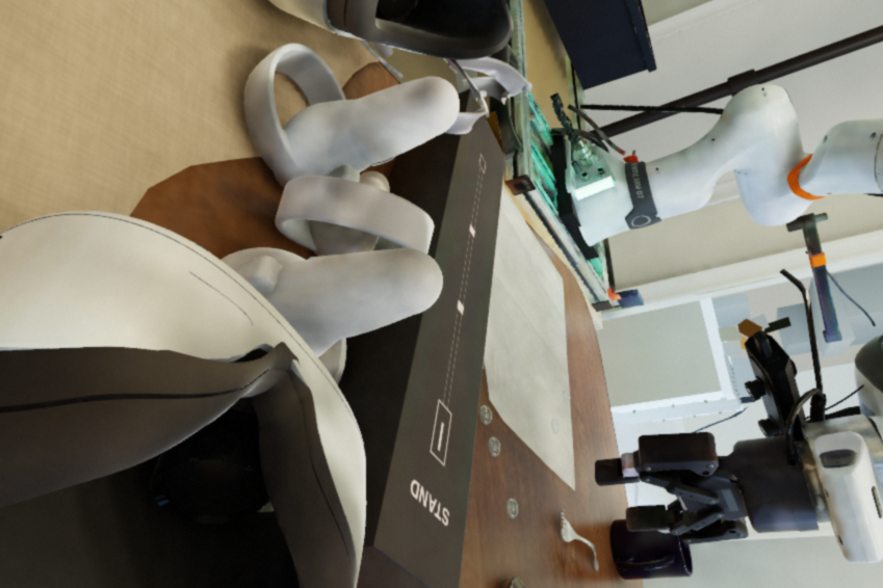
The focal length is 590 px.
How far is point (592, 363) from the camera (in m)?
1.029
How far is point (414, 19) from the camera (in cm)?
49.7
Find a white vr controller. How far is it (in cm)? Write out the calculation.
Position in the image: (391, 118)
Opposite edges: (244, 104), (417, 145)
Size in the image = √((417 − 244)² + (145 − 104)²) = 178 px
Actual size ≈ 10.8 cm
Distance = focal length × actual size / size in the image = 590 × 10.8 / 178 = 35.8 cm
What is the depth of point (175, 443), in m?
0.157
